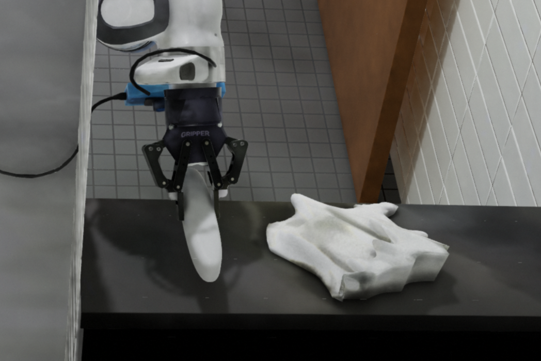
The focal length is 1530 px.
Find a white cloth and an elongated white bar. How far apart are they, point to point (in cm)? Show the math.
White cloth: at (313, 227), depth ≈ 204.6 cm
Elongated white bar: at (195, 193), depth ≈ 201.7 cm
Difference in the image plane ≈ 16.3 cm
Depth difference = 204.6 - 201.7 = 2.9 cm
Distance = sqrt(difference in the image plane^2 + depth difference^2) = sqrt(16.3^2 + 2.9^2) = 16.6 cm
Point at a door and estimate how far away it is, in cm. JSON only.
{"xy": [377, 101], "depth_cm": 328.3}
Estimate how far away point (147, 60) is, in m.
3.749
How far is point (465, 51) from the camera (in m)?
3.005
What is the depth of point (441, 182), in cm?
315.5
